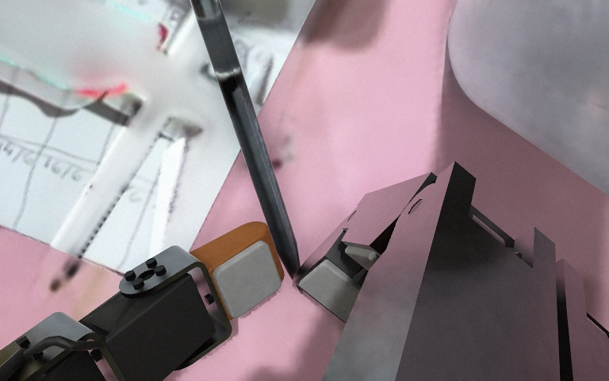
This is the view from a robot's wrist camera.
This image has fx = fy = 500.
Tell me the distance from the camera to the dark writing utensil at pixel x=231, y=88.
about 187 millimetres
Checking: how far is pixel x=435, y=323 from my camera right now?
about 80 millimetres
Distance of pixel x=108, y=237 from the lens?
about 214 millimetres
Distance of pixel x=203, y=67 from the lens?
about 194 millimetres
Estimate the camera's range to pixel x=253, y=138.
about 194 millimetres
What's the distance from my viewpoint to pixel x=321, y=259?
about 183 millimetres
